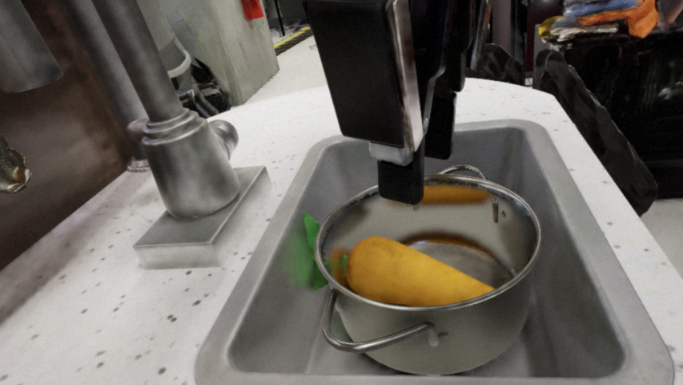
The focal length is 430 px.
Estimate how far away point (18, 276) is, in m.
0.267
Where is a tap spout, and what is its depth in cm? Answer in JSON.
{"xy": [22, 70], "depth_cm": 14.2}
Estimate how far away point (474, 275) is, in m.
0.294
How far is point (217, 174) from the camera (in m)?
0.253
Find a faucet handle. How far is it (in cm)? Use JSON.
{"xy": [231, 134], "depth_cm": 29.3}
